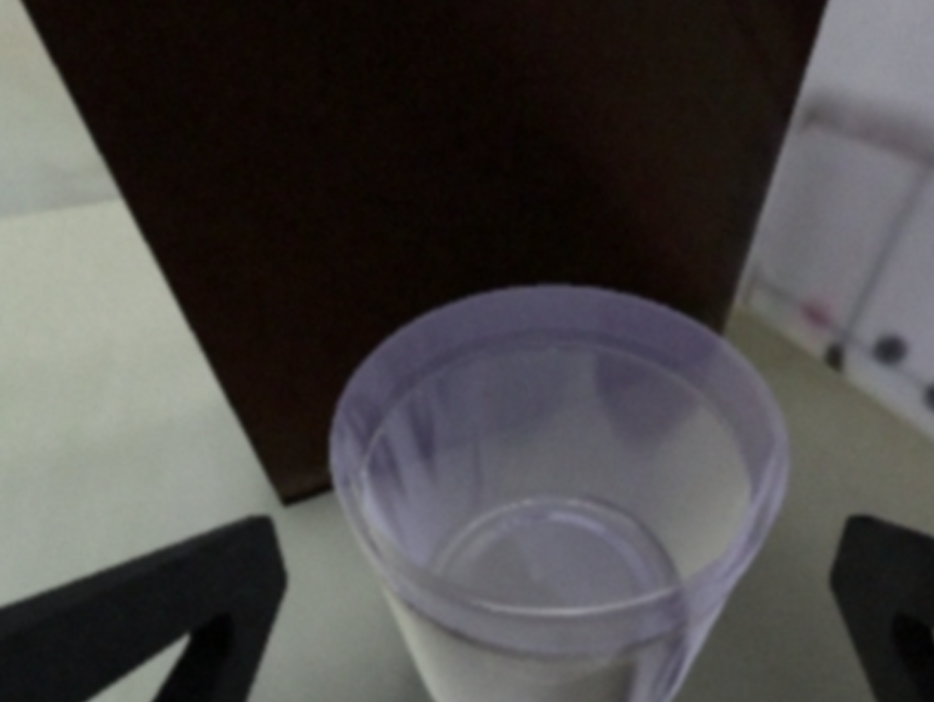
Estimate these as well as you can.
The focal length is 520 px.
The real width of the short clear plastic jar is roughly 0.073 m.
